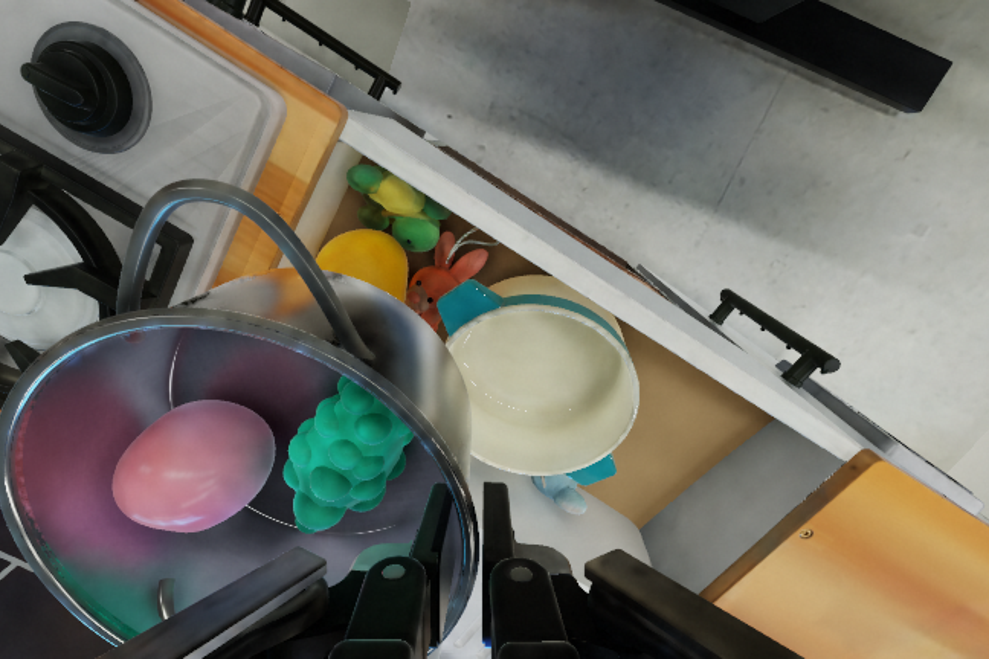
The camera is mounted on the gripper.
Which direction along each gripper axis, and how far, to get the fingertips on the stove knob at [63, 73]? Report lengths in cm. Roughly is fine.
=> 16 left; 14 up; 7 forward
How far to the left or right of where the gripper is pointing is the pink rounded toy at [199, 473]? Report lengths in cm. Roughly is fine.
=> 8 left
